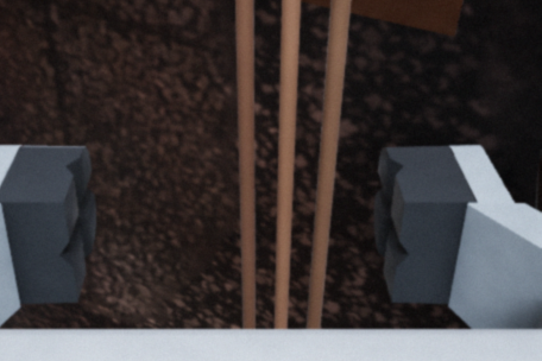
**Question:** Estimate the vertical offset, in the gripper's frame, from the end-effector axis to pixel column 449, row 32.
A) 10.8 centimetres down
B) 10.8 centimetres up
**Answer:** A

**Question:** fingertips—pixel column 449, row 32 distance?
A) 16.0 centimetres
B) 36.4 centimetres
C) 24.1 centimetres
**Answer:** B

